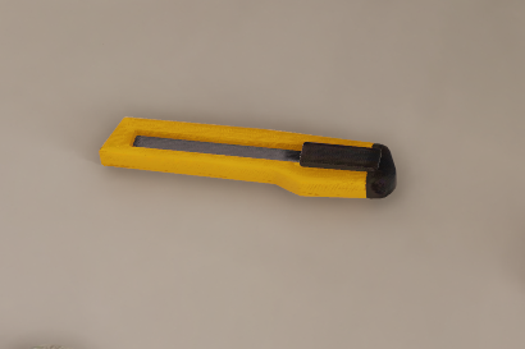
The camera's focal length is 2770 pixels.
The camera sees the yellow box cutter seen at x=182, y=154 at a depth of 4 ft.
